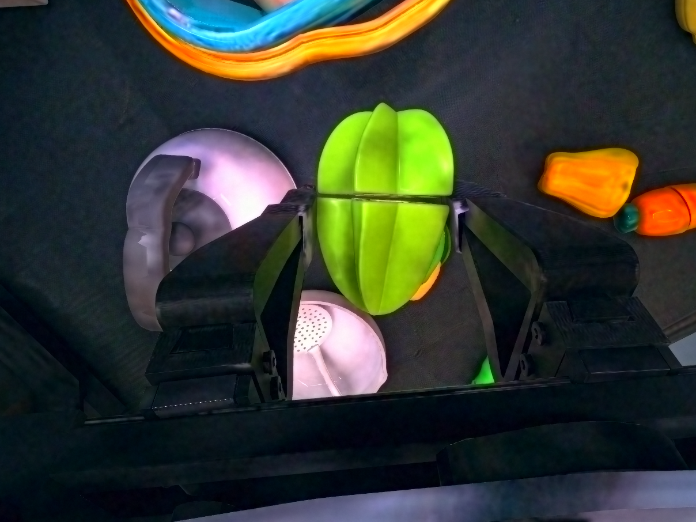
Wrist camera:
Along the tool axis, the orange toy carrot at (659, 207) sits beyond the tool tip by 3 inches.
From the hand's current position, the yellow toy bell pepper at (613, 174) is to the right.
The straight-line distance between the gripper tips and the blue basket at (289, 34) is 3 inches.
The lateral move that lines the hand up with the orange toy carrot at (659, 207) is 8 inches right.
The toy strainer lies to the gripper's left.
